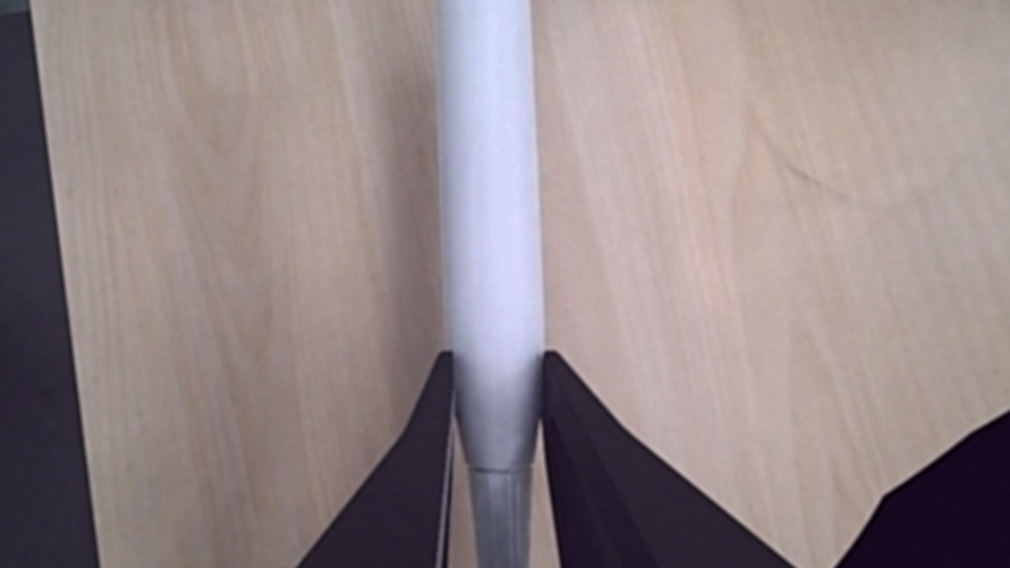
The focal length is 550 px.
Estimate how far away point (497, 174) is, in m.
0.124
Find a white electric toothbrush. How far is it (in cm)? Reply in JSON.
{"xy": [468, 84], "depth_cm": 12.8}
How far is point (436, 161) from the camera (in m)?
0.203
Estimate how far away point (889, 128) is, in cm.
20.8
